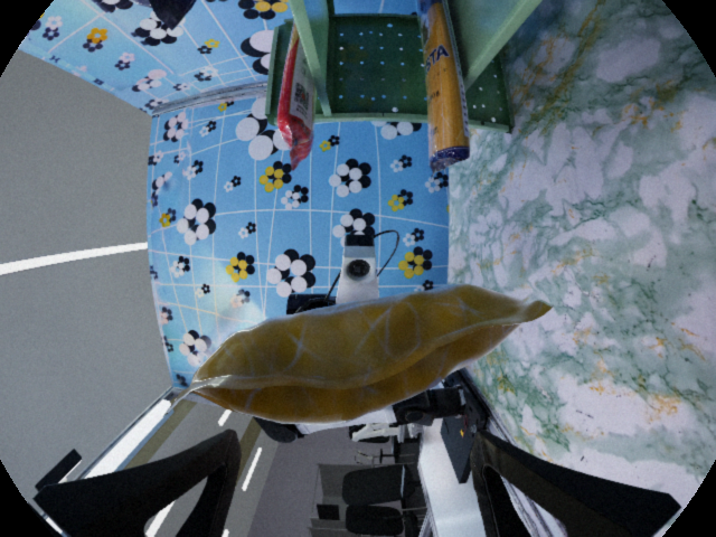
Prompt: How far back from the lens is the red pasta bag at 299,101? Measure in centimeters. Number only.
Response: 22.0

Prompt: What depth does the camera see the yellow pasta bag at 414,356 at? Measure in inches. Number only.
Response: 1.9

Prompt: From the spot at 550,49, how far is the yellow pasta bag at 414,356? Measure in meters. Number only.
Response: 0.385

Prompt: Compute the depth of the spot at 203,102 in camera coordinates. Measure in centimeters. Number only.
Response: 68.8

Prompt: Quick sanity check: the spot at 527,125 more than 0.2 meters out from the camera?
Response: Yes.

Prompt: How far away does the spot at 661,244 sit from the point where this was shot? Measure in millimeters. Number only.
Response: 121

